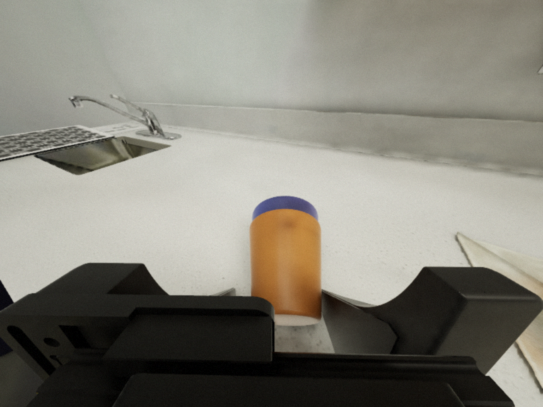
(1) What three-part shift, in the hand's frame, reaches the point at column 343, row 177? Use a full sentence.
Solution: Relative to the jaws and in their own frame, the point at column 343, row 177 is 6.0 inches to the right, 2.1 inches up and 10.1 inches forward.
(2) For alignment with the point at column 182, row 258, would you move the gripper left or right? Use a full sentence.
Solution: In this image, the point at column 182, row 258 sits on the gripper's left.
(3) Am I, at my fingertips, closer than 3.8 inches to the point at column 423, row 256? Return a boolean.
Solution: false
(4) Along the line the hand is pointing, how far ahead of the fingertips does the point at column 182, row 258 lie? Use a full sentence.
Solution: The forward distance from the fingertips along the approach axis to the point at column 182, row 258 is 2.0 inches.
